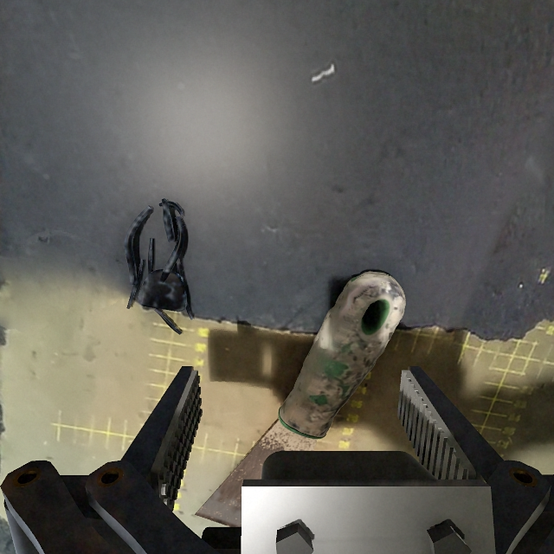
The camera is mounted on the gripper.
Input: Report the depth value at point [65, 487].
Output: 8.9 centimetres
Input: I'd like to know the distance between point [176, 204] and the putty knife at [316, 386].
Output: 13.3 centimetres
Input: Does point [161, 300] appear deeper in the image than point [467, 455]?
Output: Yes
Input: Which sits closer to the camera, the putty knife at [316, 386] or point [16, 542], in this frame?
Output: Point [16, 542]
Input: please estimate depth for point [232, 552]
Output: 7.8 centimetres
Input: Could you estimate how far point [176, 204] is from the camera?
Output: 21.3 centimetres
